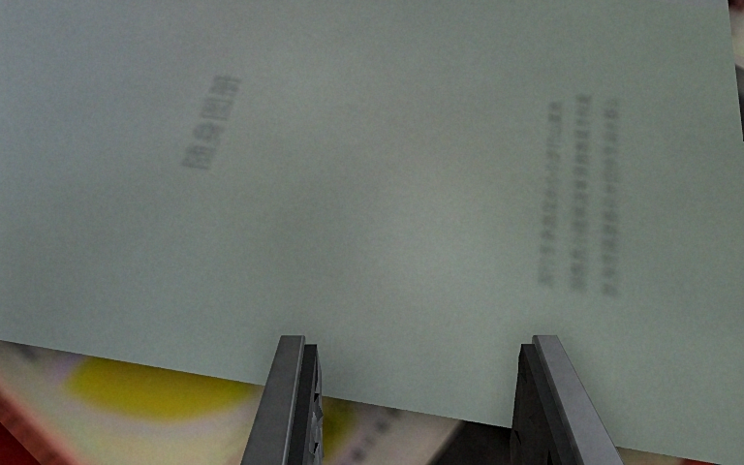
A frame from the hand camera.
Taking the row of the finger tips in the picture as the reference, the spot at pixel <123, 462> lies below it.
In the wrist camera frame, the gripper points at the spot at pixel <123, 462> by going down.
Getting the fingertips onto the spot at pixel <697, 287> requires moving 0.061 m to the right, 0.002 m up and 0.036 m forward.
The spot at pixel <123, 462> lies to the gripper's left.
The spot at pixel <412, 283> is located 0.036 m from the end effector's fingertips.
